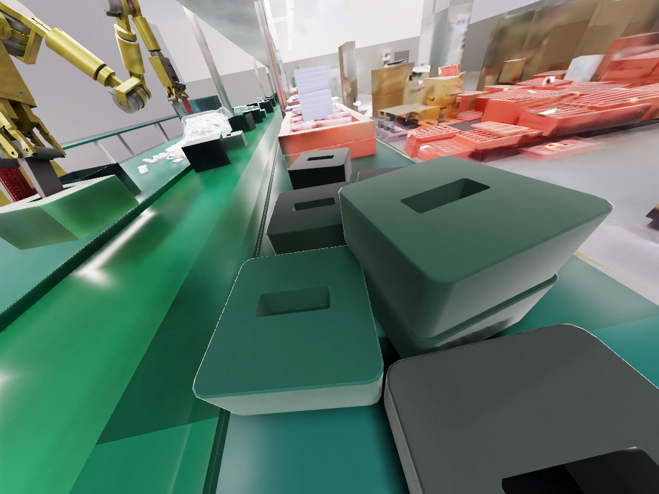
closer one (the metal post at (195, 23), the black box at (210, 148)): The black box.
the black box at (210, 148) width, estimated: 0.137 m.
